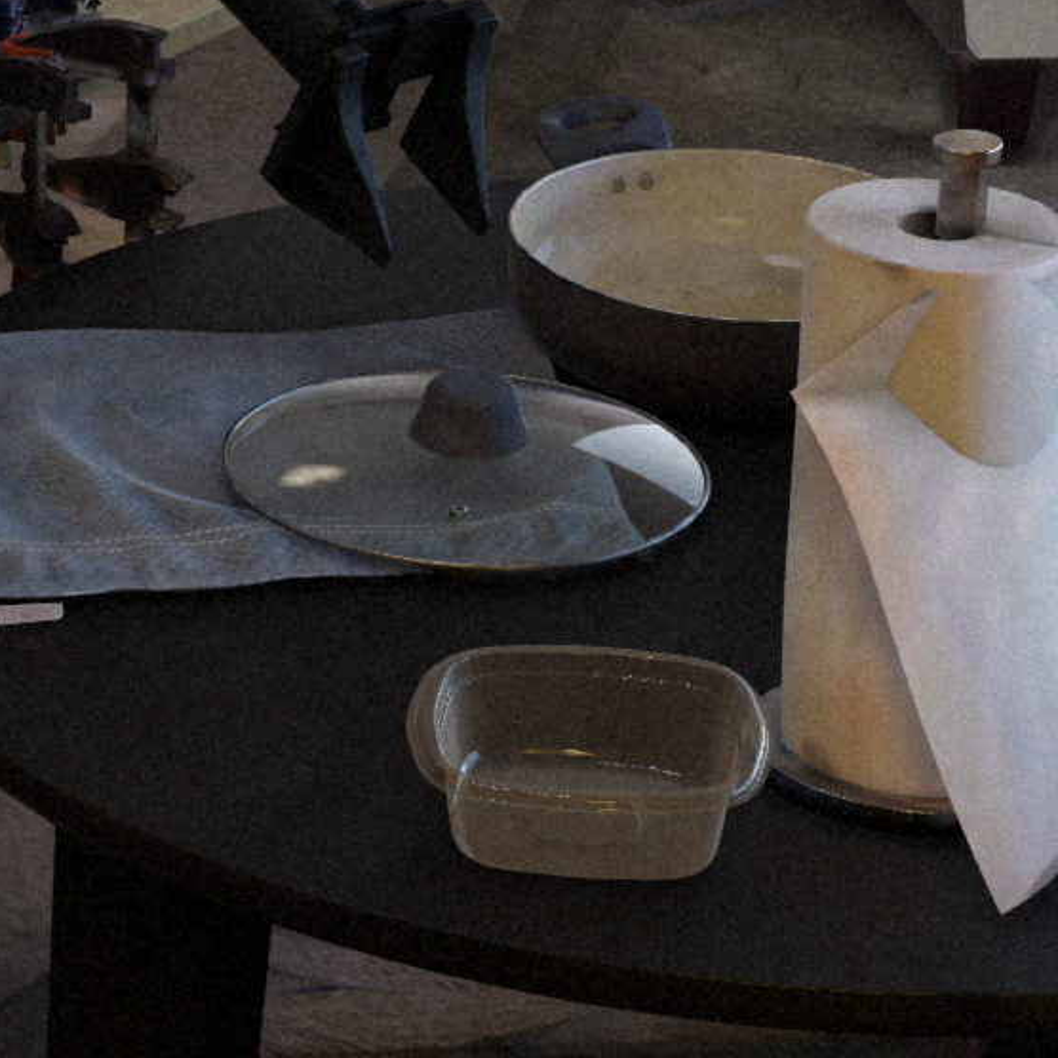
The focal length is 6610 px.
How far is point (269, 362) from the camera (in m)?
3.763
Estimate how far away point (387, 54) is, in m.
3.617
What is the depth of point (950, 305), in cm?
315.0
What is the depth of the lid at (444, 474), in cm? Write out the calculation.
Real span ~ 26.7 cm
Edges: (225, 474), (709, 474)
Span in pixels = 709 - 225 = 484 px
Depth = focal length * real span / span in pixels = 6610 * 26.7 / 484 = 364.6 cm
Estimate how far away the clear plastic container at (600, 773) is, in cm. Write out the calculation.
Real span ~ 17.3 cm
Edges: (411, 749), (768, 775)
Span in pixels = sqrt((768 - 411)**2 + (775 - 749)**2) = 358 px
Depth = focal length * real span / span in pixels = 6610 * 17.3 / 358 = 319.4 cm
